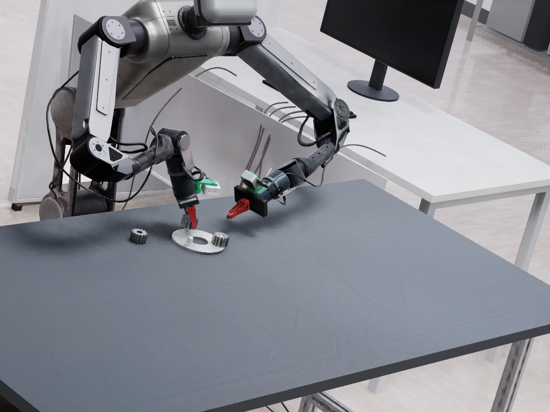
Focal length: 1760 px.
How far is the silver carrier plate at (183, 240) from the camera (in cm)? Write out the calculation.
Physical size ≈ 13.7 cm
Opposite edges: (171, 235), (224, 248)
Apparent size = √((224 - 171)² + (248 - 235)²) = 55 px
Distance from the camera = focal length · physical size / apparent size = 1760 · 13.7 / 55 = 438.4 cm
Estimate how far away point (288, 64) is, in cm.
475.5
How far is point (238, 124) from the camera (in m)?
5.89
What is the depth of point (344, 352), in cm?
406.7
